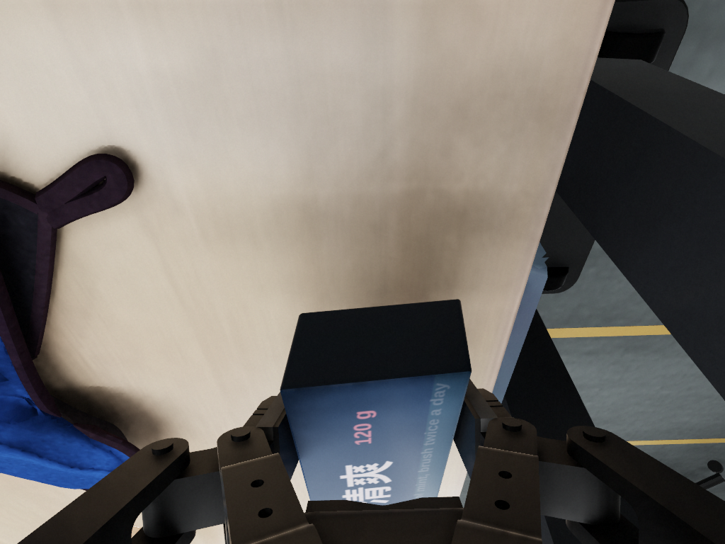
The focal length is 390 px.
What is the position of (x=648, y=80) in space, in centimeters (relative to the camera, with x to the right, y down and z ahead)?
(35.6, -23.9, 49.0)

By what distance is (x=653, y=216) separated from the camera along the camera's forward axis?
0.376 m

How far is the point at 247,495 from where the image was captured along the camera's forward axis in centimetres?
7.2

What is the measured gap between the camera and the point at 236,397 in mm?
227

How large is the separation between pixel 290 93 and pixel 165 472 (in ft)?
0.356

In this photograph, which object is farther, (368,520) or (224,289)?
(224,289)

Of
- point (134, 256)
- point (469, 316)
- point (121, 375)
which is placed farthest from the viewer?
point (121, 375)

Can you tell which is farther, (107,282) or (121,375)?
(121,375)

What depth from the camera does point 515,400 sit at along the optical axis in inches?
27.73

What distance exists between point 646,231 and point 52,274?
46.4 centimetres

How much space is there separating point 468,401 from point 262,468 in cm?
6.8

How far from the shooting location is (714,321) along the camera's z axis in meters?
0.312

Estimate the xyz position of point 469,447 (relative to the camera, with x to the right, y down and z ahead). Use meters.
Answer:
(0.032, 0.053, 0.119)

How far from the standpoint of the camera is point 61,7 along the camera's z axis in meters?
0.106

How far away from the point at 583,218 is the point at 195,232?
0.478 m

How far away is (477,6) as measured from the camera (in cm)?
10.8

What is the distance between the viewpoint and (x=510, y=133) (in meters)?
0.130
